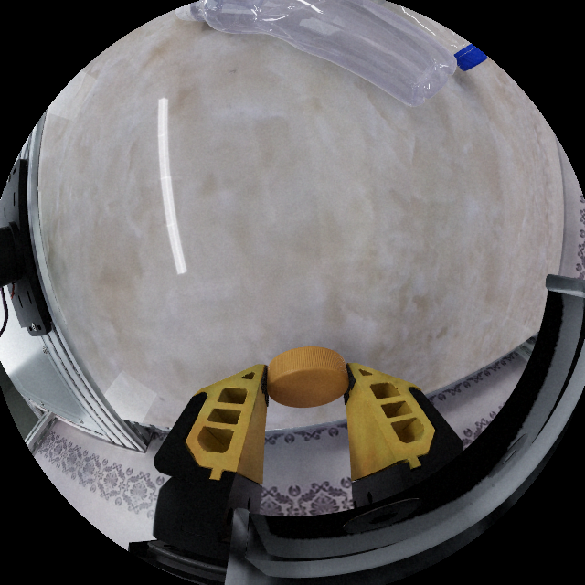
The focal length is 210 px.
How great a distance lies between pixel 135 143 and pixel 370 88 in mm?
154

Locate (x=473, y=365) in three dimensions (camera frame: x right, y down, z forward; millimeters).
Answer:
(213, 85, 173)

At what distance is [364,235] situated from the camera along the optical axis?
117mm

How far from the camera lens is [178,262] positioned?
0.376 ft

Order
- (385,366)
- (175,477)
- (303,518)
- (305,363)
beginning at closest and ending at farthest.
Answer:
(303,518), (175,477), (305,363), (385,366)

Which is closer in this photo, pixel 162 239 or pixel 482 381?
pixel 162 239

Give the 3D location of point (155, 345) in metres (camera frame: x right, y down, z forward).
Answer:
(-0.103, 0.039, 0.132)

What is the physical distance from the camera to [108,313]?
0.121m

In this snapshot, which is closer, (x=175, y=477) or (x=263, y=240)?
(x=175, y=477)

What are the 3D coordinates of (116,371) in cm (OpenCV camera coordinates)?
(-16.5, 7.4, 14.0)

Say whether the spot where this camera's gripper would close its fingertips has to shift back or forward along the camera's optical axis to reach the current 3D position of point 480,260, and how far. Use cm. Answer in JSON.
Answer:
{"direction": "forward", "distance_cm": 2.4}

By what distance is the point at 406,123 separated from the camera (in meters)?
0.092

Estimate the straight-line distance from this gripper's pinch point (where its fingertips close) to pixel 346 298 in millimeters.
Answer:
52

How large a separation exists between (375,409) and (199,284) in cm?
11.3

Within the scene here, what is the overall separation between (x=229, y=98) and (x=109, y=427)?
397 mm

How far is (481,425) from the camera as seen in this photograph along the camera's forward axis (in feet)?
0.554

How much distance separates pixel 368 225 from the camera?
0.115 metres

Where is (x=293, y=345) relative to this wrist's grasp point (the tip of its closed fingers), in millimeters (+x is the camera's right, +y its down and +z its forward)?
(-6, -5, 35)

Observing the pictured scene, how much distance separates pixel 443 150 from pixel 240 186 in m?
0.142

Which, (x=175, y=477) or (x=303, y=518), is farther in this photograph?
(x=175, y=477)

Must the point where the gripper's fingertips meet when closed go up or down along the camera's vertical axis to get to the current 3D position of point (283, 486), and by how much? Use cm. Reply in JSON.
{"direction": "down", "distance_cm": 18.4}

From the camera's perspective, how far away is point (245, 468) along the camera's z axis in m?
0.048

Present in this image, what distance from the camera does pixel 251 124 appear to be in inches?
3.57

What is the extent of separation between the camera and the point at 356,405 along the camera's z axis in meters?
0.080

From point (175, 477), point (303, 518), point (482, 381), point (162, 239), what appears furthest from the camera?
point (482, 381)

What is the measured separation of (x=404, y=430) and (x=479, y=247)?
0.158 metres

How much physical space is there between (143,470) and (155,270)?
0.972 feet
